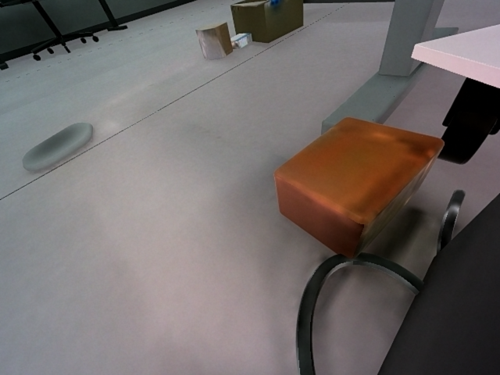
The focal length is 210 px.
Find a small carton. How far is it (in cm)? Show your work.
Pixel: (212, 46)
Edges: (200, 44), (230, 38)
Span in the image = √((230 − 200)² + (44 − 38)²) = 31 px
Actual span ≈ 12.0 cm
Distance from the camera = focal length × actual span ÷ span in the image = 210 × 12.0 ÷ 31 = 81.3 cm
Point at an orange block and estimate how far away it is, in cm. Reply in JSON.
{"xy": [359, 154], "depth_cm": 19.6}
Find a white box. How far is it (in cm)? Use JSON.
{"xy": [237, 42], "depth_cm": 82.2}
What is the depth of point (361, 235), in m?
0.160
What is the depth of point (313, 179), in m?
0.186
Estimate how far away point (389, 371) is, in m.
0.124
